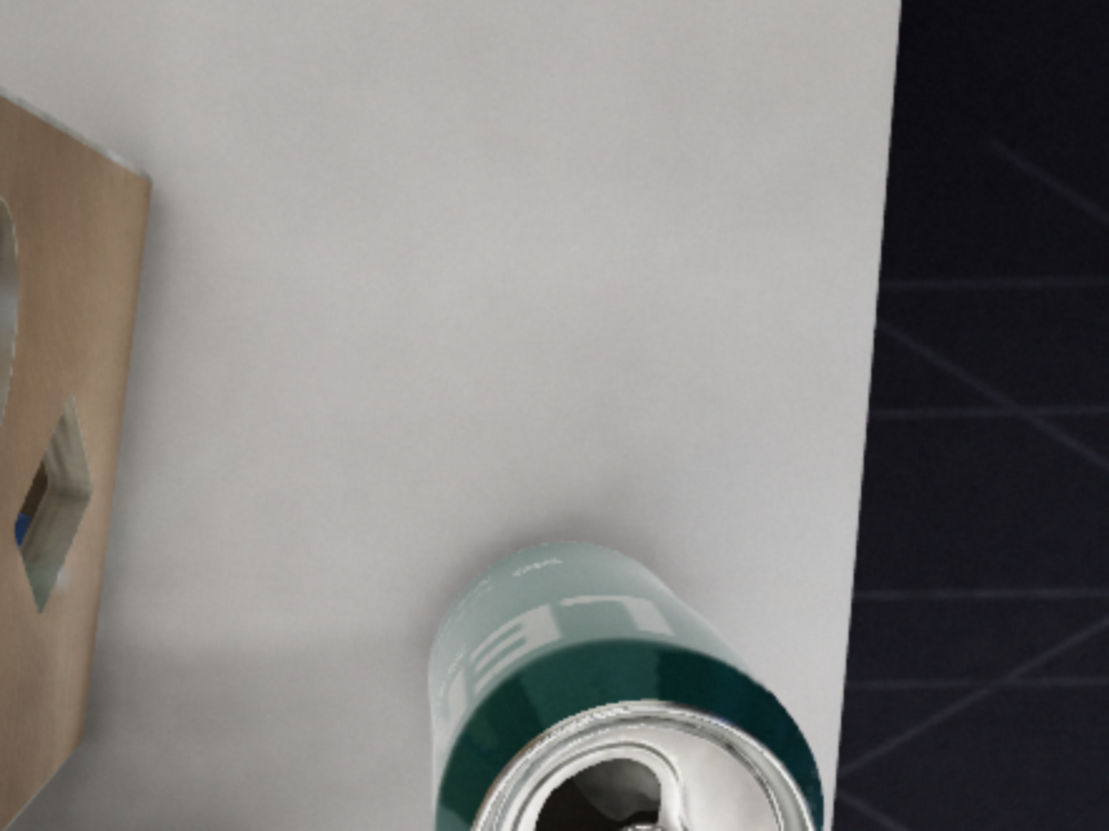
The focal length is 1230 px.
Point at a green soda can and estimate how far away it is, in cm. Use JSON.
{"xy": [602, 769], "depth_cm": 20.0}
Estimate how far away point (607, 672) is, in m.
0.19
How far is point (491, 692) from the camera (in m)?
0.20
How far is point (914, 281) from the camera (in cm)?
103.6
